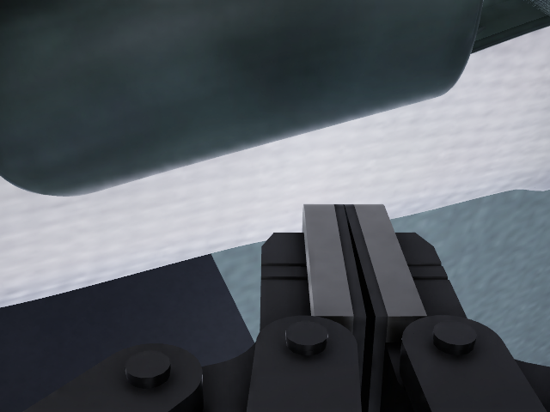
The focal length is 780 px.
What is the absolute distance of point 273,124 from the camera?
18.8 cm

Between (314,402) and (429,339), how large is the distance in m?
0.02

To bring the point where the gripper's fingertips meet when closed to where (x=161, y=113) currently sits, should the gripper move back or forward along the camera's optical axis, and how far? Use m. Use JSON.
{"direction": "forward", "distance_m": 0.041}

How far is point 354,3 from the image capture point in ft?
0.53

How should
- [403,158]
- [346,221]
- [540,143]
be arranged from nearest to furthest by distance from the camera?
[346,221] → [403,158] → [540,143]

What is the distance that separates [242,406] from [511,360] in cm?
3.1

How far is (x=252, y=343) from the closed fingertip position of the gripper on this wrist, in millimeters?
300

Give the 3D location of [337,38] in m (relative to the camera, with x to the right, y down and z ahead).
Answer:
(0.013, -0.036, 0.167)

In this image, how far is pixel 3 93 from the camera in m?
0.16

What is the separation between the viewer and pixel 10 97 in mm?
162

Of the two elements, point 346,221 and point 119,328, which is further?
point 119,328

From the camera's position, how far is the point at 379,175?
0.33 metres

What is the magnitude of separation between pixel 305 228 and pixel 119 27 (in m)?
0.06

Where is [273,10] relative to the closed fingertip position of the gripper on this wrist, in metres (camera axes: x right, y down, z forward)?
(-0.012, -0.051, 0.029)

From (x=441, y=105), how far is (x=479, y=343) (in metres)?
0.23

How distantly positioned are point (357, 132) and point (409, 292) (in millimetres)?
203

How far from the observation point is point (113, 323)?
1.392 feet

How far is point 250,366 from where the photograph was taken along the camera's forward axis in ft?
0.32

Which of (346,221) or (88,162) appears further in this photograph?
(88,162)

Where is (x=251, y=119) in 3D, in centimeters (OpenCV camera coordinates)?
(-0.6, -2.0, 18.2)

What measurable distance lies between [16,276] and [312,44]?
0.541 feet

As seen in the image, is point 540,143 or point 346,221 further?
point 540,143

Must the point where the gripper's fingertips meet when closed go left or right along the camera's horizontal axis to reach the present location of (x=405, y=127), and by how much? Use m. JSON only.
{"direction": "right", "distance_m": 0.040}

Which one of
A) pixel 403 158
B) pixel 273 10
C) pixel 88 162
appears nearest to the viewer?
pixel 273 10

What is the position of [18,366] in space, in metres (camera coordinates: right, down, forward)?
(-0.132, 0.082, 0.399)

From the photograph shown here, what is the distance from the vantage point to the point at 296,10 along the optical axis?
0.16 meters

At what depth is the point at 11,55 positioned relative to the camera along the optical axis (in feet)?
0.52
